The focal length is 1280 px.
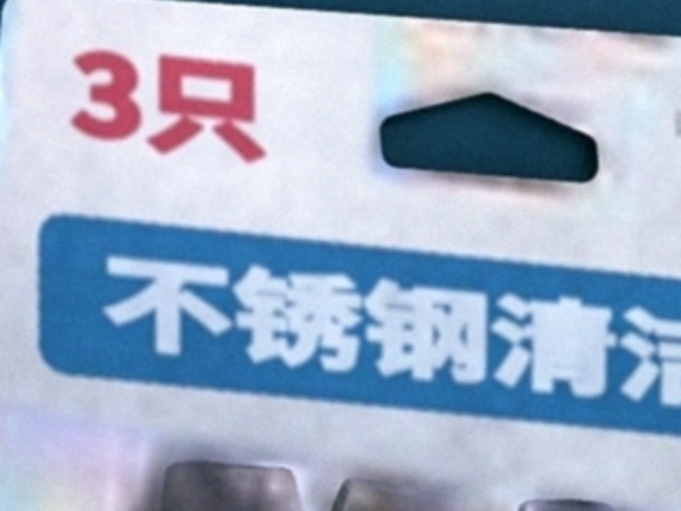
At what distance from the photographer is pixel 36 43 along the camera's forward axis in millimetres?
161

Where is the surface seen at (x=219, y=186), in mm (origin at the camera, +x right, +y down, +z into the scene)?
(-15, -9, 161)

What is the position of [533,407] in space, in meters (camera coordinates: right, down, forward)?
(0.024, 0.019, 0.162)

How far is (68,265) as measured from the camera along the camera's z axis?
0.162 m

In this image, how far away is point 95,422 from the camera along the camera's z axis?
0.537 feet

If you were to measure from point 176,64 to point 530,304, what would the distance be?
54 mm

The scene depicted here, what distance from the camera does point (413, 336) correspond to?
16.2cm

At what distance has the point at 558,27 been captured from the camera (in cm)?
16.2

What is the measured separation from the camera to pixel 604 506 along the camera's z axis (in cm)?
16.2

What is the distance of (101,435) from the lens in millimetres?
164

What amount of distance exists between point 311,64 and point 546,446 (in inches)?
2.22

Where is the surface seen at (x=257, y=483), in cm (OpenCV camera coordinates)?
(-1.0, 2.9, 16.2)

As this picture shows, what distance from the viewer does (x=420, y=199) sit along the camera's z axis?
0.527 feet

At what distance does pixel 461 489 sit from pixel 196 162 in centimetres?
5.3

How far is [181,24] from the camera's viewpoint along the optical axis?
0.160 meters

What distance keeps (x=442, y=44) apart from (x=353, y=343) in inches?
1.54

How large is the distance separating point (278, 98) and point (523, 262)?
0.121 ft

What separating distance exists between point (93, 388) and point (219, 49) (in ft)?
0.150
